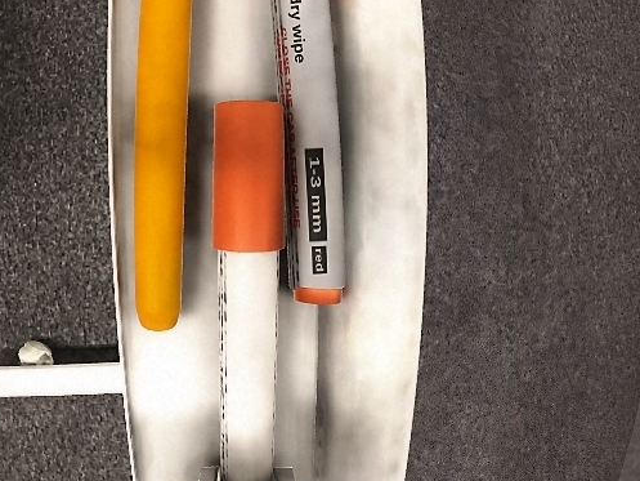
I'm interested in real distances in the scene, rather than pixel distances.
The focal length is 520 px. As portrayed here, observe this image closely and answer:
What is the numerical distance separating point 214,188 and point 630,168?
1.46 metres

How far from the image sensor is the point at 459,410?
1150 mm

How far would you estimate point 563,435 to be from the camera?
4.237ft

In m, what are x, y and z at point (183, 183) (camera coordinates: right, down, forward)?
(-0.038, -0.016, 0.141)

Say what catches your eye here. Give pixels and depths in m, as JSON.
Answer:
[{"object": "yellow marker", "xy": [157, 268], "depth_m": 0.137}, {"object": "orange capped marker", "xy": [253, 404], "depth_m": 0.145}]

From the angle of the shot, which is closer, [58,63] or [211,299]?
[211,299]

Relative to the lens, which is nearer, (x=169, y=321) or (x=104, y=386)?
(x=169, y=321)

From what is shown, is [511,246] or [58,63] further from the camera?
[511,246]

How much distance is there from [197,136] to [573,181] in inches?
49.29

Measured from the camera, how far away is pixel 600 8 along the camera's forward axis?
47.01 inches

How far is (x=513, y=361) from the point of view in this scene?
1187 millimetres

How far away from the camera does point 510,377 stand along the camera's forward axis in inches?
46.87

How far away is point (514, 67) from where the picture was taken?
1106mm

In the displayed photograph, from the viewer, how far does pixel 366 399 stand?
6.13 inches

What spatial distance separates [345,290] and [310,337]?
0.070 ft

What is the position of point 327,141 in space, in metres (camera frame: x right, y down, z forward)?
(0.003, -0.028, 0.146)

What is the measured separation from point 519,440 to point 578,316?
1.175 ft

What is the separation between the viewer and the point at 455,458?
1.17m
